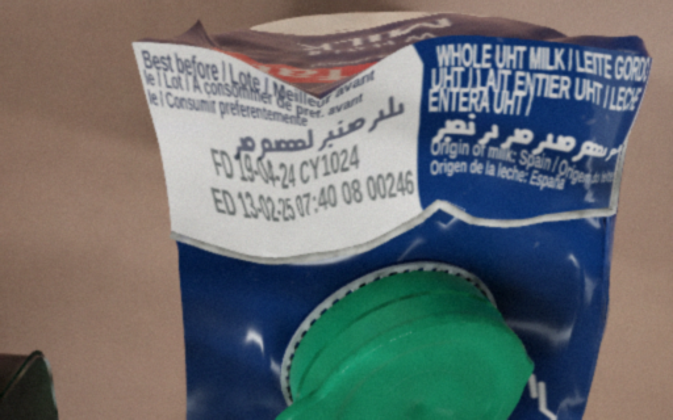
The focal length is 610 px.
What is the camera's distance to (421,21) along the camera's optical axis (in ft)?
0.488

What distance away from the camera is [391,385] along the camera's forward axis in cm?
8.0

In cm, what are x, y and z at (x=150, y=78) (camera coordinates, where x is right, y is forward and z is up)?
(-2.1, 6.9, 1.5)

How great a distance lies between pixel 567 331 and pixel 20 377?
0.076 m

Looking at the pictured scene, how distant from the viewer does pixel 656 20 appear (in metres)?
0.262

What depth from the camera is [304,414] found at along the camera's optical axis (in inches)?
3.01

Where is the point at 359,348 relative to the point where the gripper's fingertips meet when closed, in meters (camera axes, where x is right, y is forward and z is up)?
(-0.004, -0.020, 0.007)

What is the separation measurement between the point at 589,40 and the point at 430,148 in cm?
2.2

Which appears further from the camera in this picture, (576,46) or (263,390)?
(263,390)

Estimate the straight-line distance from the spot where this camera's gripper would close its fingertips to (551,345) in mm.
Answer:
27

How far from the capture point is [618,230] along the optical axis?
0.982ft

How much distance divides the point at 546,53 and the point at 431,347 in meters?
0.038

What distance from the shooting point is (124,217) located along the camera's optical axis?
298 millimetres

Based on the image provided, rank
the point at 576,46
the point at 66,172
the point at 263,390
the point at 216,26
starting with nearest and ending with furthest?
the point at 576,46
the point at 263,390
the point at 216,26
the point at 66,172

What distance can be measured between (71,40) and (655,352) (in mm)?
326

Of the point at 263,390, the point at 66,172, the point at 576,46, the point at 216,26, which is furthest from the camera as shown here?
the point at 66,172

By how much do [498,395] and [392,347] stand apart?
2.3cm

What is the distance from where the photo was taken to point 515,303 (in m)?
0.093

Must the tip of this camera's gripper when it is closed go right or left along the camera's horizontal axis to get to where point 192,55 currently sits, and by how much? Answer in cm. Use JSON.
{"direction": "left", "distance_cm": 2.3}

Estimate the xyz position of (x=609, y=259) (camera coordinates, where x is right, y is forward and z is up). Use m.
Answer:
(0.038, 0.085, -0.007)

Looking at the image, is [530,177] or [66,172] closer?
[530,177]

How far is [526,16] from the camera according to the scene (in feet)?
0.859

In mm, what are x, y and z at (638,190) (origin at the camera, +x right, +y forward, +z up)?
(143, 291, 9)

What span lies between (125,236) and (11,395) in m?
0.241

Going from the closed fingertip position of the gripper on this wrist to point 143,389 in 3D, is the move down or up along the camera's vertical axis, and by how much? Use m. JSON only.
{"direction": "down", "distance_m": 0.074}

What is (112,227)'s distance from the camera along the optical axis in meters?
0.300

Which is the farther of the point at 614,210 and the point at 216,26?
the point at 216,26
